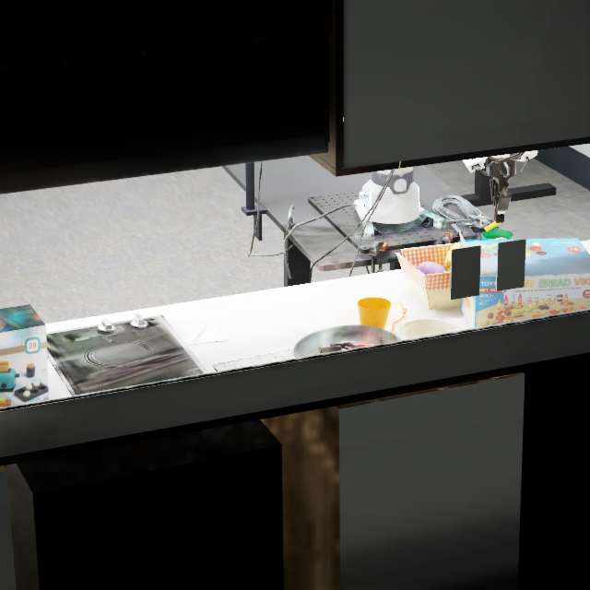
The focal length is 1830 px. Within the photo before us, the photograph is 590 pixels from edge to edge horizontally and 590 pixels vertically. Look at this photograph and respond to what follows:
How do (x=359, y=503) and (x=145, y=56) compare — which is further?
(x=359, y=503)

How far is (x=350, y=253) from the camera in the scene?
4987 mm

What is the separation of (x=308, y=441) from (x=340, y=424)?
0.725 ft

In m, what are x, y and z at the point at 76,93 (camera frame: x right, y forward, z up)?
(-0.421, 3.518, 0.387)

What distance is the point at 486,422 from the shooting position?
4131 mm

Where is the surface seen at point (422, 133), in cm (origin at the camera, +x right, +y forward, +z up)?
(26.7, 382.1, 33.8)

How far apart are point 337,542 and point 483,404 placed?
451mm

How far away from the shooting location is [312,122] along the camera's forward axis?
3.73 meters

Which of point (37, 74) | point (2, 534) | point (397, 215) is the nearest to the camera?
point (37, 74)

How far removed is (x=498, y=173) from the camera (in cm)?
457.9

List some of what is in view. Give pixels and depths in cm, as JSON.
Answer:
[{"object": "flat white sheet", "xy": [206, 331], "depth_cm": 430.0}, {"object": "cup", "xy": [372, 313], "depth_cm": 421.4}]

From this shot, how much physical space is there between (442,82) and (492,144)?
0.19m

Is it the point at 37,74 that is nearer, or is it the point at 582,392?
the point at 37,74

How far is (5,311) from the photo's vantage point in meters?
3.79

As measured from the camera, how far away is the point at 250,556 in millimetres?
4140

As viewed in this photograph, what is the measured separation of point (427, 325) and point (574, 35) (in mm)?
785

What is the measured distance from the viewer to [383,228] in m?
5.13

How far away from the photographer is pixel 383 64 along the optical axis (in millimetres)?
3734
